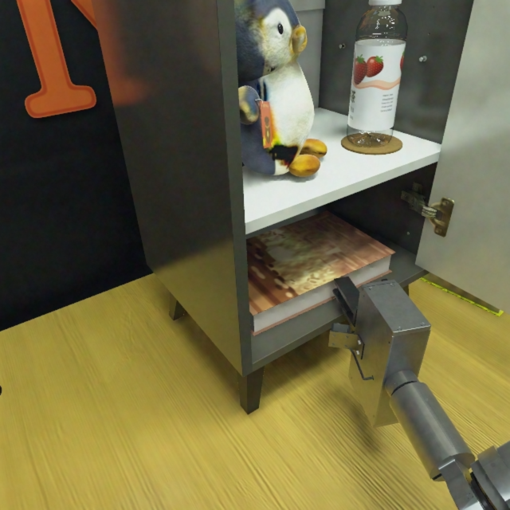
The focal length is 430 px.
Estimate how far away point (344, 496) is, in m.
0.544
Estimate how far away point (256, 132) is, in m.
0.512
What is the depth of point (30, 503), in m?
0.549
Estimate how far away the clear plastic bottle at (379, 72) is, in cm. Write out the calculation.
Real size ≈ 6.3 cm
Edge pixels: (353, 69), (400, 75)
Size in pixels = sqrt((400 - 353)^2 + (75 - 69)^2) = 47 px
Distance from the camera = focal length * real size / size in pixels = 430 * 6.3 / 47 = 57.6 cm
